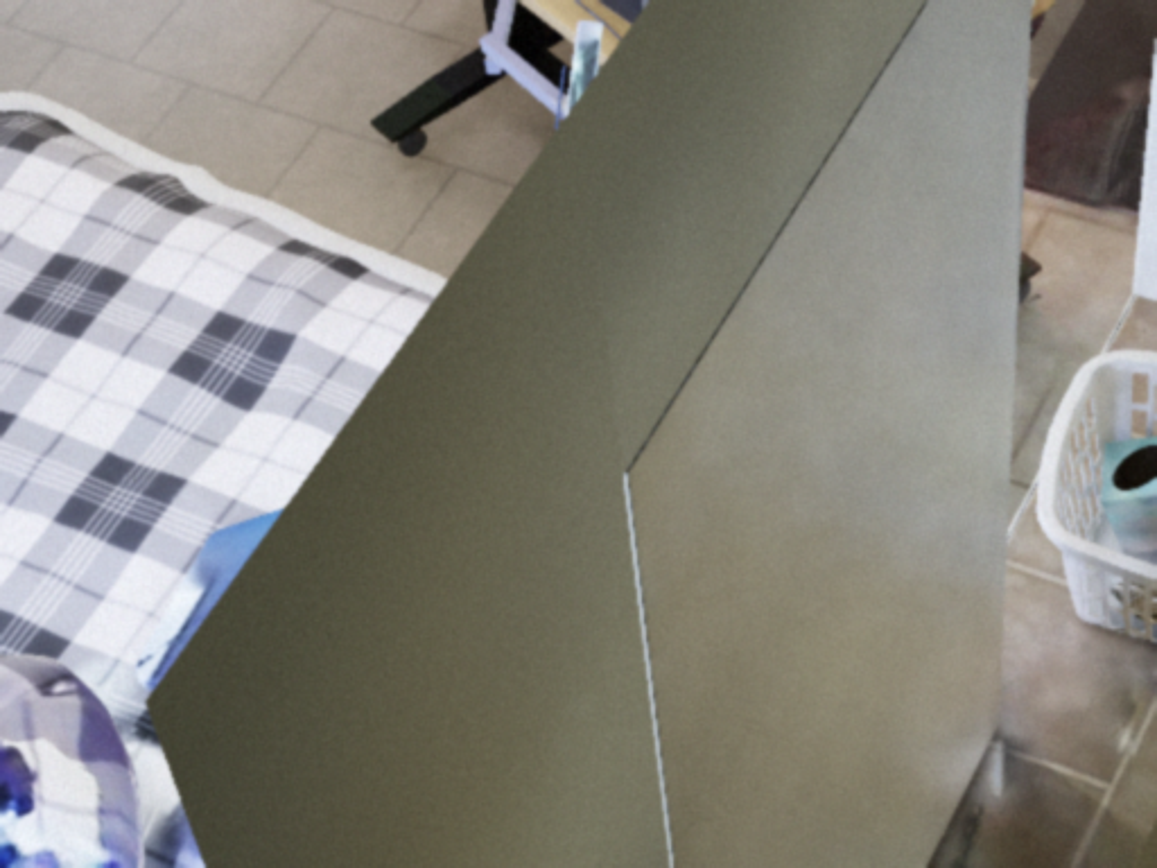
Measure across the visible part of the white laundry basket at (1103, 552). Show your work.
True size ≈ 39.3 cm
Edges: (1097, 357), (1097, 626)
Apparent size = 626 - 357 = 269 px
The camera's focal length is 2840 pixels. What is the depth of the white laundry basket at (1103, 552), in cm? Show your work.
Distance from the camera = focal length * true size / apparent size = 2840 * 39.3 / 269 = 414.9 cm
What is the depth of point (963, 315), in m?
3.179
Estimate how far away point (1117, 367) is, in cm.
417.3
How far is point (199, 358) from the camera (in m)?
4.337
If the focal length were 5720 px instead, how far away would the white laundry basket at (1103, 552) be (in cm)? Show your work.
Distance from the camera = focal length * true size / apparent size = 5720 * 39.3 / 269 = 835.7 cm
